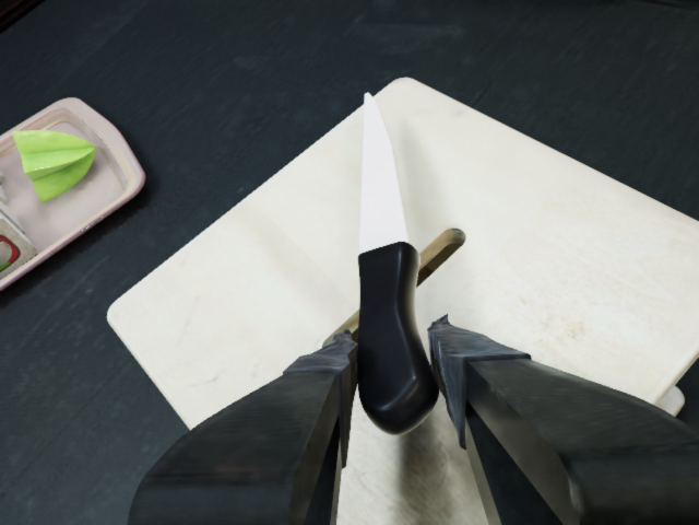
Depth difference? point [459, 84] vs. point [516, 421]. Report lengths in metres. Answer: 0.309
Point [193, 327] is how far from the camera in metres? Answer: 0.197
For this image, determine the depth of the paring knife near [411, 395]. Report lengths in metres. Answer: 0.130
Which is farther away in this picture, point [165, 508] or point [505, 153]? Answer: point [505, 153]
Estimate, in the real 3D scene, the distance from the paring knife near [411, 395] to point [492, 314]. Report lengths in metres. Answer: 0.056
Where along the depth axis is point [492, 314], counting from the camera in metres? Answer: 0.176
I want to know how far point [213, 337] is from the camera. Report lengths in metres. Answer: 0.193
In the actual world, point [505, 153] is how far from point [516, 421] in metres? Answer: 0.137
